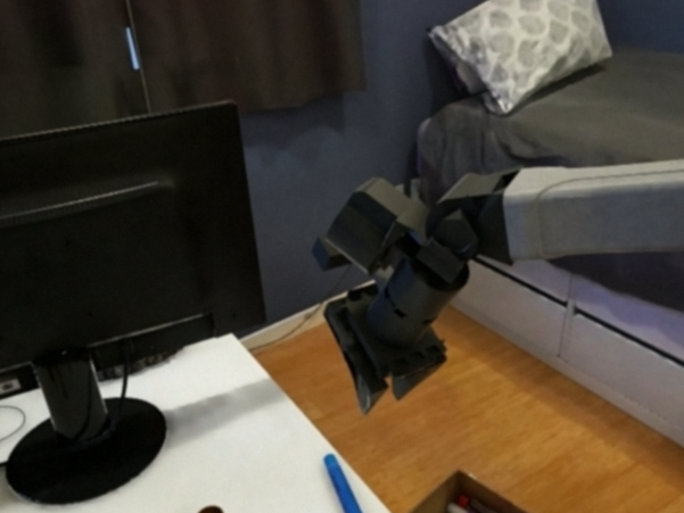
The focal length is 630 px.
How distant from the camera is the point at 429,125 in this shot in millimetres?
2330

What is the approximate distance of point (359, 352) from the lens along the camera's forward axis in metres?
0.605

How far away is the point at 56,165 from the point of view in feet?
2.329

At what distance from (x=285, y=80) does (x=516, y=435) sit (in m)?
1.274

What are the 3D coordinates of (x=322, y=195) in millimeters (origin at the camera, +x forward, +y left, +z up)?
(2282, 69, 216)

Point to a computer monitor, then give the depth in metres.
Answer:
(154,223), 0.768 metres

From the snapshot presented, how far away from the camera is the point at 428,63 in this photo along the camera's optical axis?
2398 mm

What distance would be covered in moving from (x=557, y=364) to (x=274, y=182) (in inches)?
44.80

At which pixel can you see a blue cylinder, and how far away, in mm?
(349, 505), 725 mm

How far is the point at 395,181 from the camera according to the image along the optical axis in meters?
2.490

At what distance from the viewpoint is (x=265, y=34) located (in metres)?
1.870

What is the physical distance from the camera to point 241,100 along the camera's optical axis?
6.242 feet

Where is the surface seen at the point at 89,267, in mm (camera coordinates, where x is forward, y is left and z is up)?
(748, 298, -15)

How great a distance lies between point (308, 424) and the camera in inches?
34.77

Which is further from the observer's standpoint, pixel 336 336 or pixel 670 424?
pixel 670 424

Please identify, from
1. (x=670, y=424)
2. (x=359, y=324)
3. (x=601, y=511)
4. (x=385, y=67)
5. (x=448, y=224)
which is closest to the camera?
(x=448, y=224)

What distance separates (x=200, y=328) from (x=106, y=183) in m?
0.250

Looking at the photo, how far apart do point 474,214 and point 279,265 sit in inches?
71.71

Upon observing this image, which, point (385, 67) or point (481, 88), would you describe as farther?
point (481, 88)
